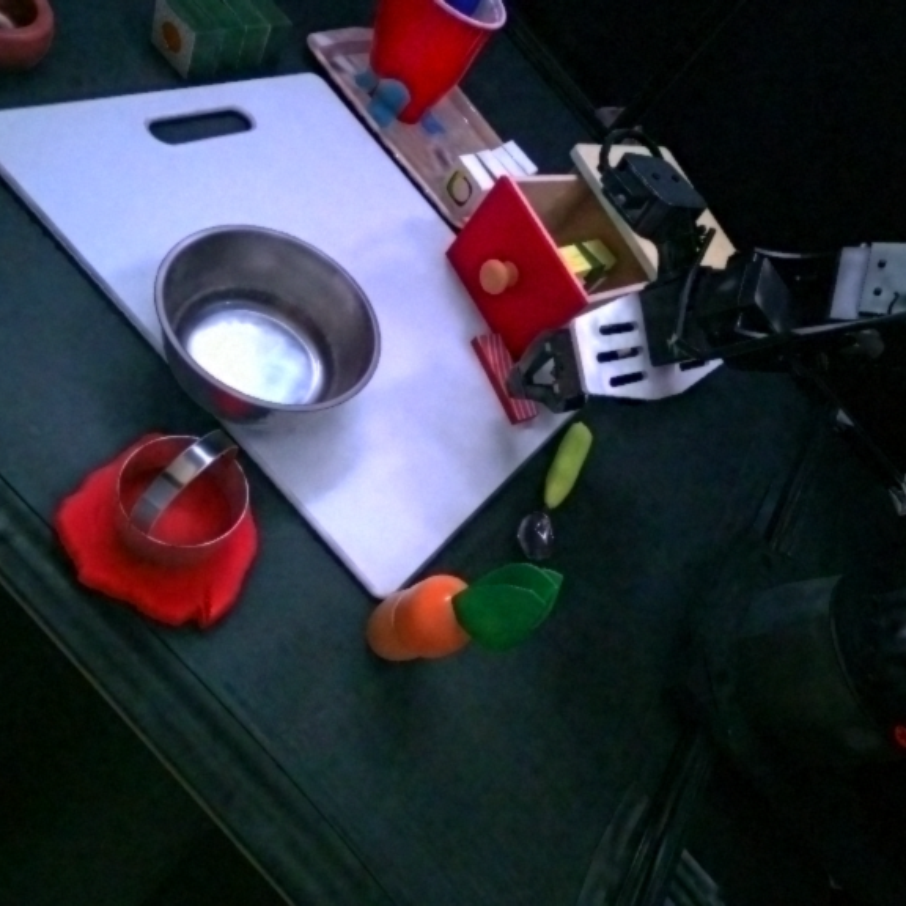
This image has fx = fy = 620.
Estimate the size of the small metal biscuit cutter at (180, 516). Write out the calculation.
True span ~ 6.3 cm
Edge pixels: (171, 435), (187, 566)
Span in pixels = sqrt((187 - 171)**2 + (566 - 435)**2) = 132 px
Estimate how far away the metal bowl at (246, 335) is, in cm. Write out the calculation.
True span ~ 12.1 cm
Edge pixels: (163, 345), (370, 303)
Span in pixels = sqrt((370 - 163)**2 + (345 - 303)**2) = 211 px
Distance = focal length * true span / span in pixels = 620 * 12.1 / 211 = 35.6 cm
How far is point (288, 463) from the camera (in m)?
0.36
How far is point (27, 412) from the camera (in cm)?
30.9
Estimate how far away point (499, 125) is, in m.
0.67
